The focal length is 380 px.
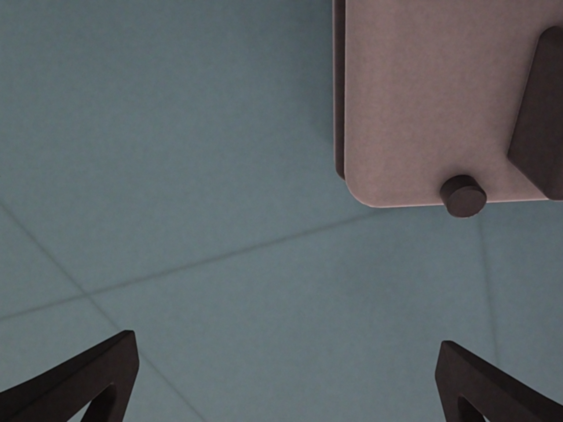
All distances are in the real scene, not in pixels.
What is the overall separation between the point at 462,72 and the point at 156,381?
99.9 cm

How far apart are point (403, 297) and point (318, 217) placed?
0.27 meters

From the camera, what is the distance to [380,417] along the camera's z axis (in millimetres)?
1047

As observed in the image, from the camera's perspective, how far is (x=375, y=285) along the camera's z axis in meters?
0.77

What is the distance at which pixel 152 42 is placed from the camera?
1.721 feet

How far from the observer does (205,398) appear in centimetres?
103.0

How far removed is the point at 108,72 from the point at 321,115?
31.9 centimetres

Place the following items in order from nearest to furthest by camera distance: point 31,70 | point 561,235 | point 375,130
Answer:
point 375,130
point 31,70
point 561,235

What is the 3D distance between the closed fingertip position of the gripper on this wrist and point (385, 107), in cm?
30.8

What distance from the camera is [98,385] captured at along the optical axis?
9.1 centimetres

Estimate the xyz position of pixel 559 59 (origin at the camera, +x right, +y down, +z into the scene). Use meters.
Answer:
(0.219, -0.119, 0.297)

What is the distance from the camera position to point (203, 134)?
598mm

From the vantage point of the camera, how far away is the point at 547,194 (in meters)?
0.32

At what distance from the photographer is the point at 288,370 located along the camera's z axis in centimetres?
94.1

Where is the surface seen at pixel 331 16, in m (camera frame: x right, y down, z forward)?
(0.066, -0.257, 0.498)

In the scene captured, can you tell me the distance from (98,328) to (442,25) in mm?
902

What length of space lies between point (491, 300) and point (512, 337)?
0.460 feet

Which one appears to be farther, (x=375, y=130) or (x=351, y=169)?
(x=351, y=169)

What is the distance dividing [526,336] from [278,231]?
0.61m

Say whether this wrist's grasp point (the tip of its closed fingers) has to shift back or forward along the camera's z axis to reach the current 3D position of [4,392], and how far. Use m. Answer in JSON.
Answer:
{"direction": "back", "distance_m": 0.041}

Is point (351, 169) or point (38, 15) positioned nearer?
point (351, 169)

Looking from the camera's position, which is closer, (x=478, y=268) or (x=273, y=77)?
(x=273, y=77)

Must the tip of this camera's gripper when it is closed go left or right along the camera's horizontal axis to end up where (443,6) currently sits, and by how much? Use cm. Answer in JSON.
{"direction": "right", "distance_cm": 13.5}

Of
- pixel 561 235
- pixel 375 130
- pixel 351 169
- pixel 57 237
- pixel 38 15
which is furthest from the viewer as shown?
pixel 57 237

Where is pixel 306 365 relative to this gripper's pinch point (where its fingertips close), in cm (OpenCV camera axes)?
(6.1, 33.7, 81.4)

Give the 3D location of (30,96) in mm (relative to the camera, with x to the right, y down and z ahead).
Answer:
(-384, -174, 575)

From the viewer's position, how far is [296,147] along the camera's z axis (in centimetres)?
60.5
